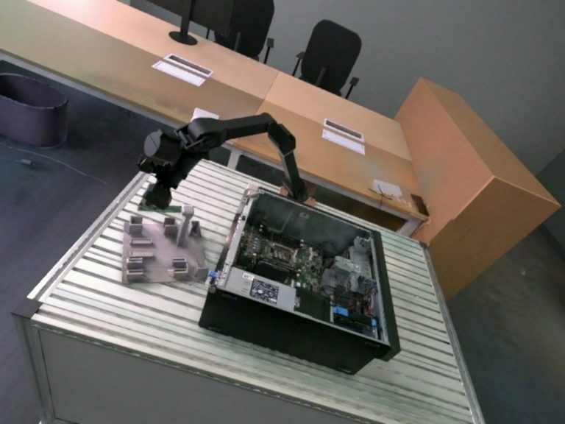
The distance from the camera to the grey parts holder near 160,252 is 92.2 cm.
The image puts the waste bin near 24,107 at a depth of 193.2 cm.
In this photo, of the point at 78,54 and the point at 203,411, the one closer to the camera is the point at 203,411.
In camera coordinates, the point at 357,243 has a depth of 105.7 cm.
